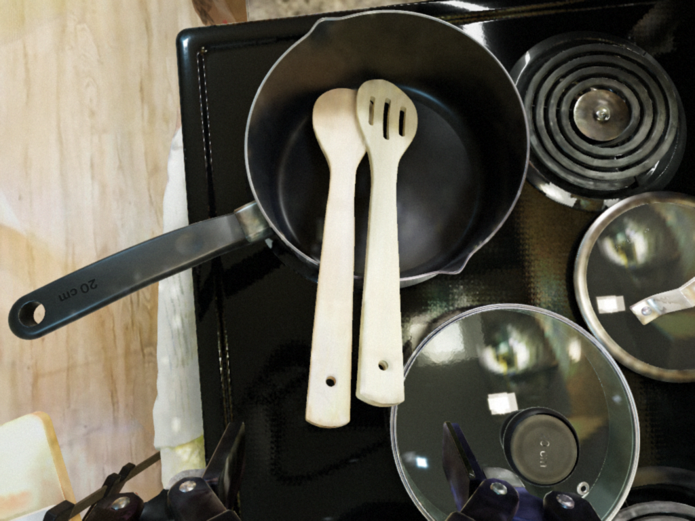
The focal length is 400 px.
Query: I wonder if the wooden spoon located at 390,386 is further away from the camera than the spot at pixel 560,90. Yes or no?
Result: No
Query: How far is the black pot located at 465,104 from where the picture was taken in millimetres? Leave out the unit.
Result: 359
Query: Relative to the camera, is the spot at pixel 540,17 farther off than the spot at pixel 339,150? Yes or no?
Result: Yes
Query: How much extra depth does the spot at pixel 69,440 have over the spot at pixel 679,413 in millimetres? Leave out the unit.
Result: 872
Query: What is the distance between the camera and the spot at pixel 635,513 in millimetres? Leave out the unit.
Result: 341
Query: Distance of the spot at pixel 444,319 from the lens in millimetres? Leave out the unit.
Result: 373
